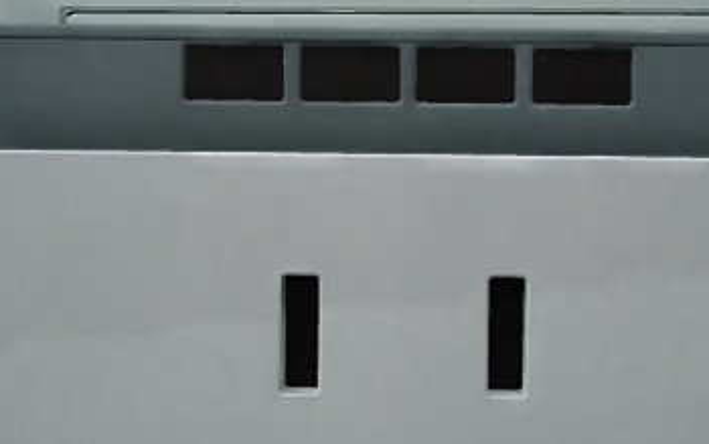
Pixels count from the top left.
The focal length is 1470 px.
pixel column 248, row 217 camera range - 9.2 cm
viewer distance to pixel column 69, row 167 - 9.2 cm
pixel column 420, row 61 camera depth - 9.7 cm
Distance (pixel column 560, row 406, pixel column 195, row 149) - 2.9 cm
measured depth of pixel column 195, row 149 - 9.7 cm
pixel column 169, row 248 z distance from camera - 9.2 cm
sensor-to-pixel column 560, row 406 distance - 9.1 cm
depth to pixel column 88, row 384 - 9.3 cm
